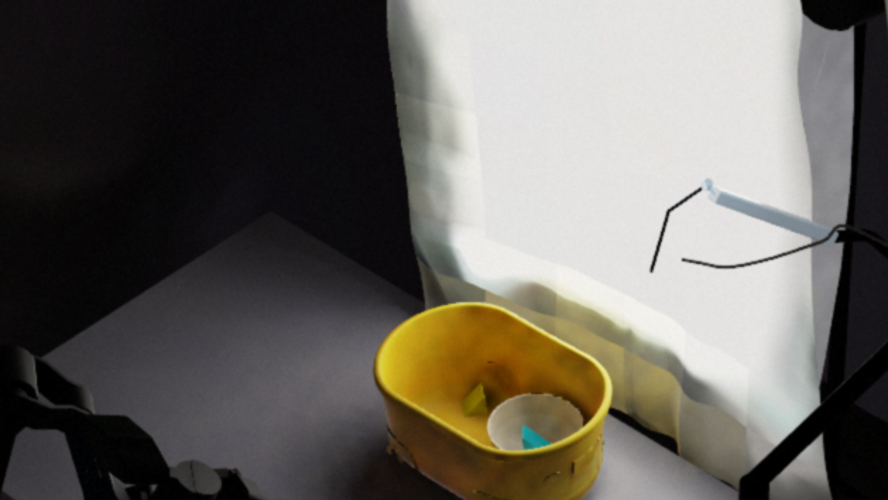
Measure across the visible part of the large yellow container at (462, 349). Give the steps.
True span ≈ 31.0 cm
Edges: (379, 346), (599, 469)
Span in pixels = √((599 - 379)² + (469 - 346)²) = 252 px
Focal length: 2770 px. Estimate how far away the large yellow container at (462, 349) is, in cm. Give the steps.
Distance = focal length · true span / span in pixels = 2770 · 31.0 / 252 = 340.8 cm
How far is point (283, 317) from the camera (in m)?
3.67
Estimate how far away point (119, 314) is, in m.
3.70
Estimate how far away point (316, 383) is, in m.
3.57
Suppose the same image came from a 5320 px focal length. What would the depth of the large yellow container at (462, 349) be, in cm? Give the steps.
Distance = focal length · true span / span in pixels = 5320 · 31.0 / 252 = 654.4 cm
